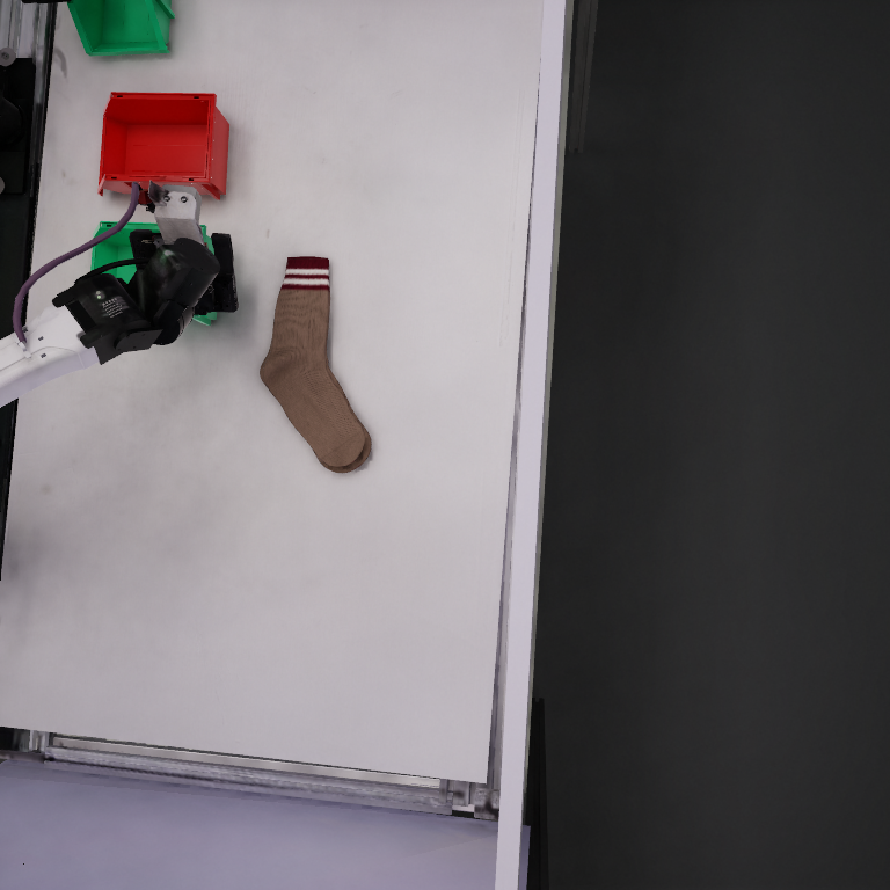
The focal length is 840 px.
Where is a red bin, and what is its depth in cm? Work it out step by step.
Position in the image: (199, 136)
Edges: (102, 142), (228, 147)
Span in the image = √((228 - 102)² + (147 - 142)²) = 126 px
Physical span ≈ 18.1 cm
Depth = focal length × physical span / span in the image = 840 × 18.1 / 126 = 120.7 cm
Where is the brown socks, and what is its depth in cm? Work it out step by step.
Position in the image: (314, 401)
Edges: (286, 272), (326, 463)
Span in the image = √((326 - 286)² + (463 - 272)²) = 195 px
Physical span ≈ 26.9 cm
Depth = focal length × physical span / span in the image = 840 × 26.9 / 195 = 115.9 cm
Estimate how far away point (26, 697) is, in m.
1.166
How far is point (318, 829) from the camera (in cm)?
106.6
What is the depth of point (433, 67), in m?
1.151
